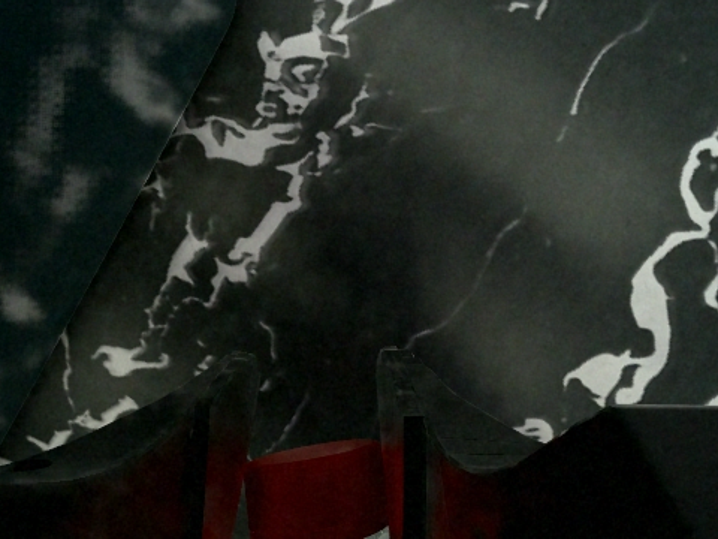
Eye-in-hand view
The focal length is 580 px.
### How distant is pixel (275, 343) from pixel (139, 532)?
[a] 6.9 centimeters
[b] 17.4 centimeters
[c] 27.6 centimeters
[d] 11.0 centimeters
d

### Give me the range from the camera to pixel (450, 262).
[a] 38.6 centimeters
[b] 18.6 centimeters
b

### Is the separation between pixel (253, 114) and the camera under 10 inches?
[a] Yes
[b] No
a

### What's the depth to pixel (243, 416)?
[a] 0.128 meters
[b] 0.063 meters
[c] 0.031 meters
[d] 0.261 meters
a

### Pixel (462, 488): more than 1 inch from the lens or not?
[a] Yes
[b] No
a

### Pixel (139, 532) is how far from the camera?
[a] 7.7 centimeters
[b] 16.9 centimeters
a

